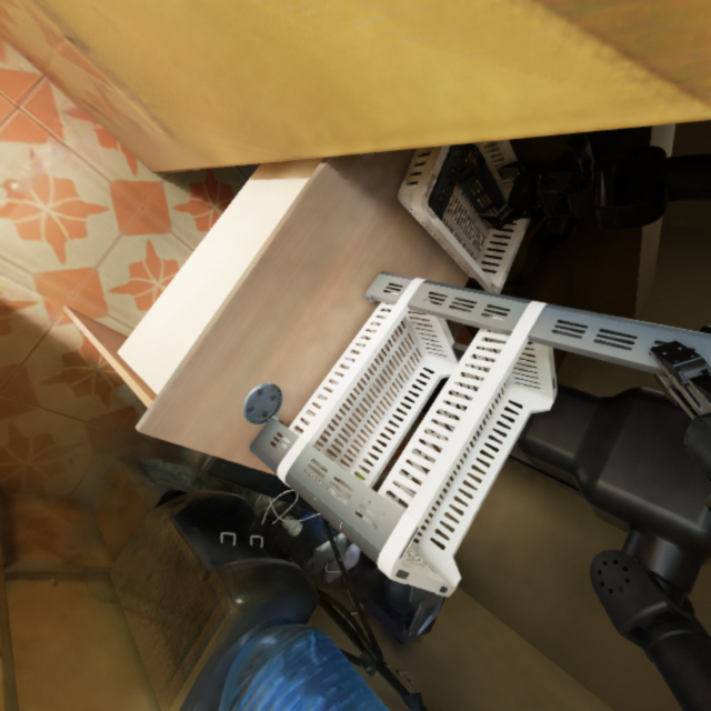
(1) Would you mind estimating how wide the blue-grey disc is?
(1) 104 mm
(2) 72 mm
Solution: (2)
(2) For this image, determine the depth of the black water dispenser at (170,579).
(1) 812 mm
(2) 228 mm
(3) 430 mm
Solution: (1)
(3) What width must the gripper clear to close on the grey slotted panel at (330,510)?
(1) 66 mm
(2) 133 mm
(3) 32 mm
(4) 16 mm
Solution: (1)
(4) Which lies at a shorter distance from the camera: the grey slotted panel at (330,510) or the blue-grey disc?
(1) the blue-grey disc
(2) the grey slotted panel
Solution: (2)
